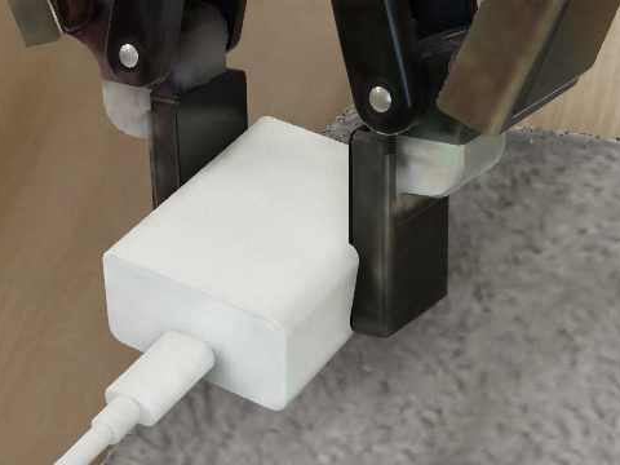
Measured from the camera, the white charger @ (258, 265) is 29.6 centimeters away.
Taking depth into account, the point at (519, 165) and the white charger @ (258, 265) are 8.7 centimeters apart.
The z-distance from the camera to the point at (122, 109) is 32.3 centimeters.
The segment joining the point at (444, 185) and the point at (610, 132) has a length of 11.5 centimeters.
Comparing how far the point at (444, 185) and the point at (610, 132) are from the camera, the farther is the point at (610, 132).
